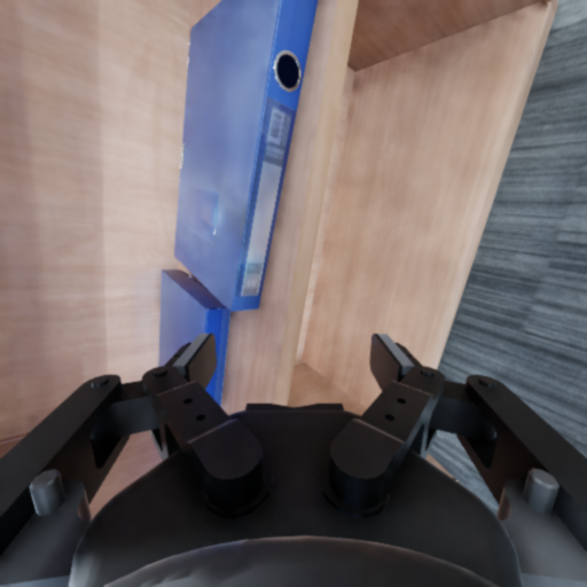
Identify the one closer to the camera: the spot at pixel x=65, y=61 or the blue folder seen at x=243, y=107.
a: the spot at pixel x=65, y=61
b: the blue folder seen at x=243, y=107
b: the blue folder seen at x=243, y=107
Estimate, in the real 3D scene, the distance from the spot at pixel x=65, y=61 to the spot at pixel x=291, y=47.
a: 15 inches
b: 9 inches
a: 15 inches
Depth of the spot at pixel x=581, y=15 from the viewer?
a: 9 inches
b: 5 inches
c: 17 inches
c: 17 inches
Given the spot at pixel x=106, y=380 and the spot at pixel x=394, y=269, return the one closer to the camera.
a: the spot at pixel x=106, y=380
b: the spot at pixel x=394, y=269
a: the spot at pixel x=106, y=380
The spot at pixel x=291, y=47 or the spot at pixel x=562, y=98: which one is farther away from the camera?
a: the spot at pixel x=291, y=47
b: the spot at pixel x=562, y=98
b: the spot at pixel x=562, y=98
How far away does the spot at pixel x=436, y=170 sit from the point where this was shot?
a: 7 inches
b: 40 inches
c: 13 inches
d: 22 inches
d: 22 inches
